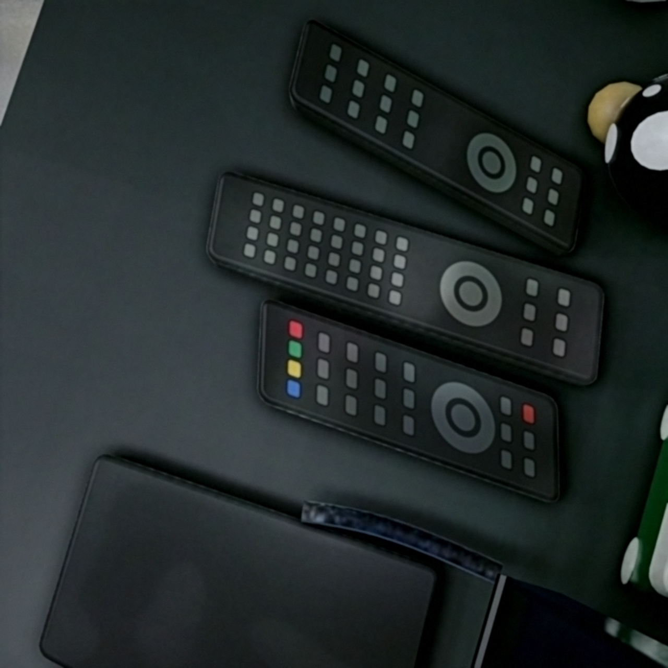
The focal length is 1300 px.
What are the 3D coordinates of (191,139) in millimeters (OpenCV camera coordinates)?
(-72, -98, 658)

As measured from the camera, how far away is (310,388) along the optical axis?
62.1 centimetres

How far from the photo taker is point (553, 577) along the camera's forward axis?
2.052 feet

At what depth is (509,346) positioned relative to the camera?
0.617 metres

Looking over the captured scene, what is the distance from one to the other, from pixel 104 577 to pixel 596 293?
0.268 meters

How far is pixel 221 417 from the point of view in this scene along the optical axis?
640mm

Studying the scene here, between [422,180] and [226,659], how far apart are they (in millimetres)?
250

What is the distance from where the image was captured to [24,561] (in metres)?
0.634

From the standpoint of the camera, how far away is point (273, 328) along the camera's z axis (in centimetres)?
62.5

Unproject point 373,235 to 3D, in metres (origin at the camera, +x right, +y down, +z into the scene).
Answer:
(0.019, -0.048, 0.626)

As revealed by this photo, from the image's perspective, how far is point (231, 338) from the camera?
645mm

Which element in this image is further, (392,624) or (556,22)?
(556,22)

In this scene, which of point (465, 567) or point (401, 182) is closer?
point (465, 567)

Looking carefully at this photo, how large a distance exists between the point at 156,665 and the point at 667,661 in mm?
360

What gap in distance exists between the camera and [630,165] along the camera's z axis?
59.7cm

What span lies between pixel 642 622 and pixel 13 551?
306 millimetres
